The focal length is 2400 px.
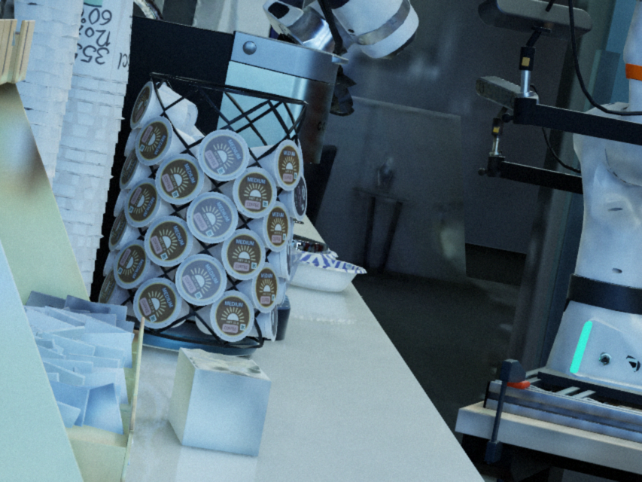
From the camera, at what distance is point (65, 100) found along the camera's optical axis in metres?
2.206

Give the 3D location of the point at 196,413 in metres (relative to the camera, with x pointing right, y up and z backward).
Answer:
(-0.099, -0.136, -1.908)

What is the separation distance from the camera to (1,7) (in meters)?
1.836

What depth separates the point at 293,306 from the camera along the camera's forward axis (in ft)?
10.044

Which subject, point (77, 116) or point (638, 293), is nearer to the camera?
point (77, 116)

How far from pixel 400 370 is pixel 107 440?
1.135 m

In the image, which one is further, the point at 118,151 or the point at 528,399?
the point at 528,399

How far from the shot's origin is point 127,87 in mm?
2615

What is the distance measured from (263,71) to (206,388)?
774 millimetres

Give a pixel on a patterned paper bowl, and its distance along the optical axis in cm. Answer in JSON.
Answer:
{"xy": [327, 279], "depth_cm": 330.1}

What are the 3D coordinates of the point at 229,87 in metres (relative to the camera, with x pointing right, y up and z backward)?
(-0.096, 0.161, -2.524)

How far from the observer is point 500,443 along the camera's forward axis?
3.109 m

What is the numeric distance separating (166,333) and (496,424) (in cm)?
77.7

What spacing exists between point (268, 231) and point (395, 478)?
50.7 centimetres

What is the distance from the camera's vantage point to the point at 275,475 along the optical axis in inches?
73.12

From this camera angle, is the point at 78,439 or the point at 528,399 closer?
the point at 78,439

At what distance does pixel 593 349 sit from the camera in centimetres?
331.4

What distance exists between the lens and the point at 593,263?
3.329 metres
